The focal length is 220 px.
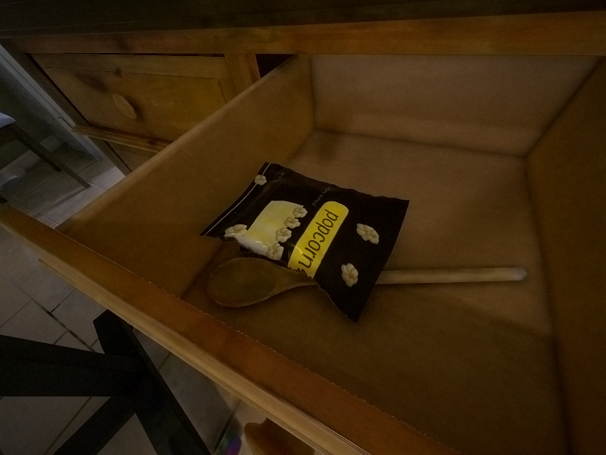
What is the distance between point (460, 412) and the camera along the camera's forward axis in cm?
15.8

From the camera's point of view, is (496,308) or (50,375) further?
(50,375)

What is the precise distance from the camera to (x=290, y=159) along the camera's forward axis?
37.1 cm

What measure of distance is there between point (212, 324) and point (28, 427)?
48.25 inches

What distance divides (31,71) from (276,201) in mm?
743

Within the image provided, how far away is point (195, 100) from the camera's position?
350 mm

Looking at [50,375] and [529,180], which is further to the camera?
[50,375]

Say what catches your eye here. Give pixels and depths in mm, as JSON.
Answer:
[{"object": "chair", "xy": [6, 129], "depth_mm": 1137}, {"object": "wooden spoon", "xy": [238, 280], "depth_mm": 233}, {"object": "dark snack bag", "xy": [351, 264], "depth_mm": 192}]

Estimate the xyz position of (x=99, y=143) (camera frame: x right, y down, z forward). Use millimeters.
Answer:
(-597, -246, 647)

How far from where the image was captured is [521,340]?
181 mm

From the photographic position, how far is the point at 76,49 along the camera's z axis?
0.384 metres

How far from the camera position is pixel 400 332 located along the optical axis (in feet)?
0.637

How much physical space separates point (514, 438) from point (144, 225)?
30.7 cm

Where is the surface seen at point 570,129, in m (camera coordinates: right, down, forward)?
(0.288, -0.105, 0.238)

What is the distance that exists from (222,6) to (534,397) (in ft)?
1.414

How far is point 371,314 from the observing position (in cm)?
20.6

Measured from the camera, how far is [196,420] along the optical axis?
668 millimetres

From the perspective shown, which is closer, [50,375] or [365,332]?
[365,332]
